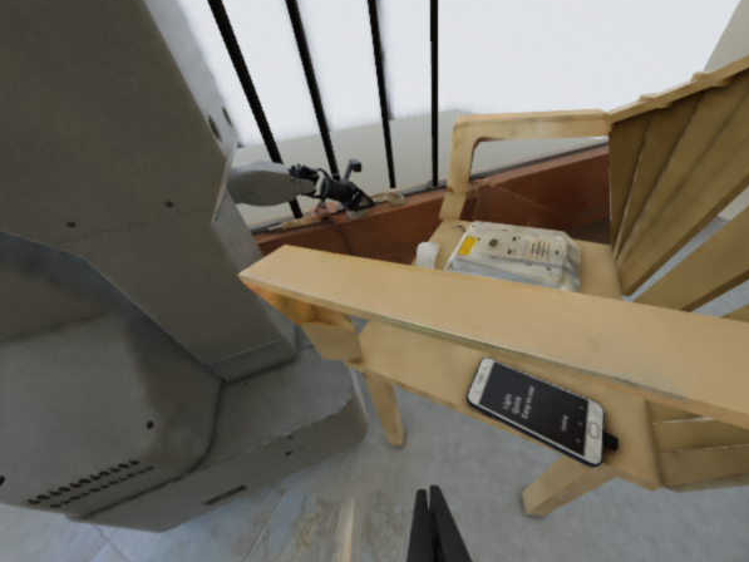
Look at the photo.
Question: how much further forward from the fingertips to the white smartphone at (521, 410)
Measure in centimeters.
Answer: 18.2 cm more.

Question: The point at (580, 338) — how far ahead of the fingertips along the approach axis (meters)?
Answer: Around 0.030 m to go.

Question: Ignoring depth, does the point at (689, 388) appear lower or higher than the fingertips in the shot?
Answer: The point at (689, 388) is higher in the shot.

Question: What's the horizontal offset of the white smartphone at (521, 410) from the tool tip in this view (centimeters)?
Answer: 13.4 cm to the right, roughly.

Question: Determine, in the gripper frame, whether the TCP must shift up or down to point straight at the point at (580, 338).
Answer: The gripper should go up.

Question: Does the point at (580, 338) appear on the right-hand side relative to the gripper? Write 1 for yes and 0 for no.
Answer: 1

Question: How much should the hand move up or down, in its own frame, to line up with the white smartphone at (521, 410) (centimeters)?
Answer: It's 13.1 cm down in the gripper's frame.

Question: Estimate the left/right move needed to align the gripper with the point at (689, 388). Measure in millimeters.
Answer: Estimate: 92 mm to the right.

